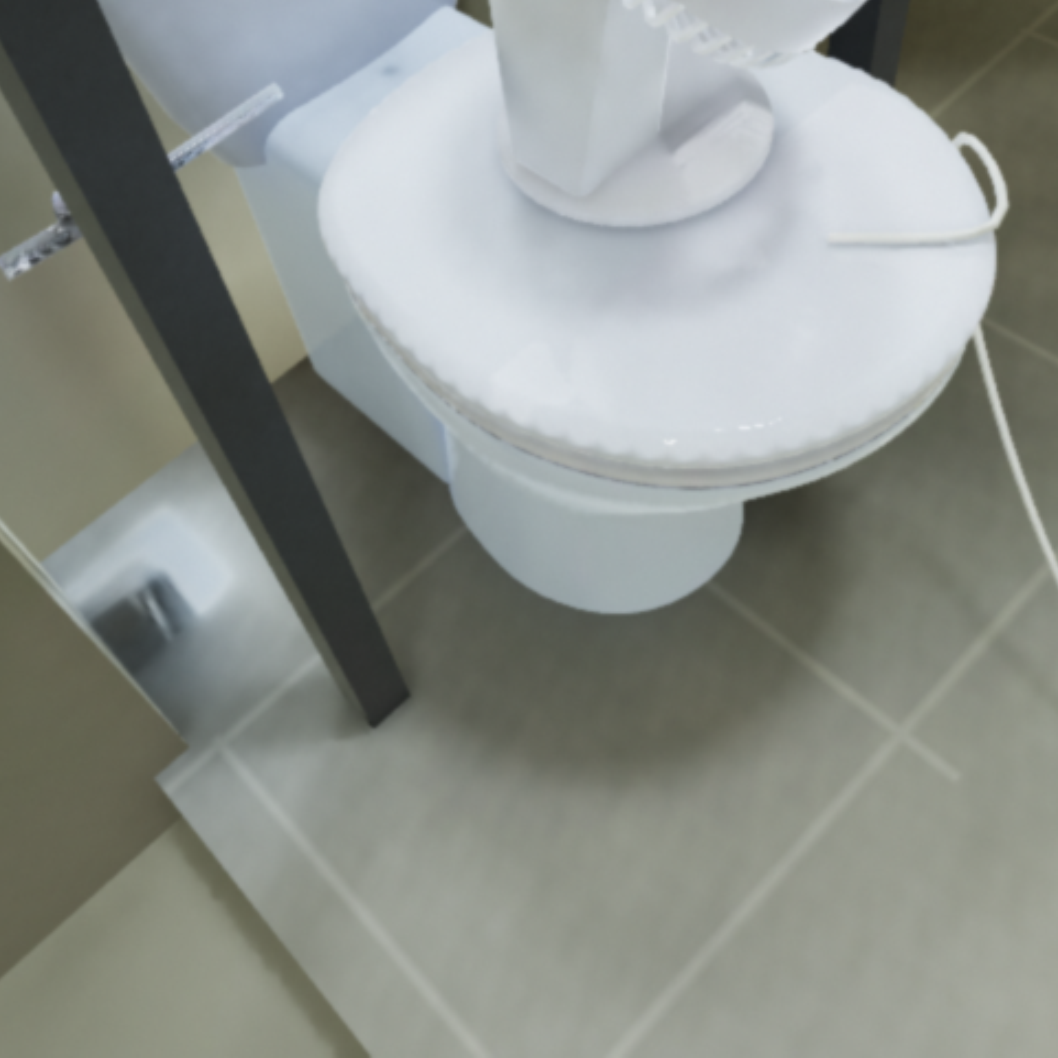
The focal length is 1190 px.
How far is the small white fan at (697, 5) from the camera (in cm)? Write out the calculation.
True span ≈ 20.1 cm
Edge pixels: (490, 10), (866, 1)
Span in pixels = sqrt((866 - 490)^2 + (10 - 1)^2) = 376 px
Distance = focal length * true span / span in pixels = 1190 * 20.1 / 376 = 63.6 cm
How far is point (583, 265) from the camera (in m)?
0.714
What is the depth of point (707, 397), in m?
0.646
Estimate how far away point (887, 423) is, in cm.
66.3
